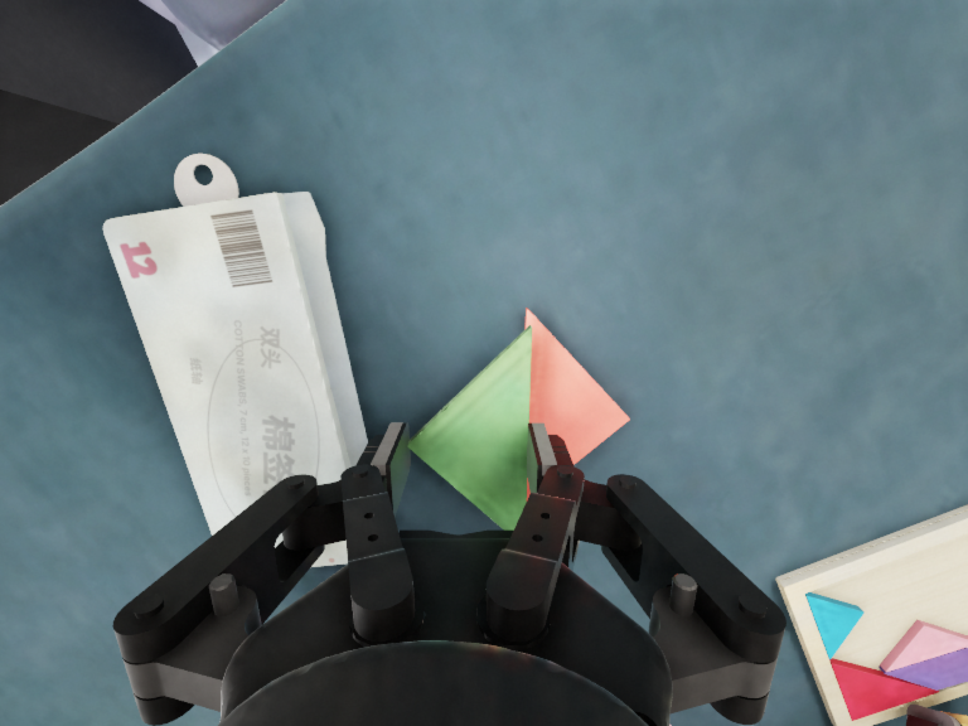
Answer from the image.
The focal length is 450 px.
1. To aim at the white flat package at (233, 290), must I shift up or down in what my camera sees?
up
2. left or right for the white flat package
left
3. How much further along its pointing direction must the tool tip go to reach the level of the white flat package, in meters? Digits only.
0.021
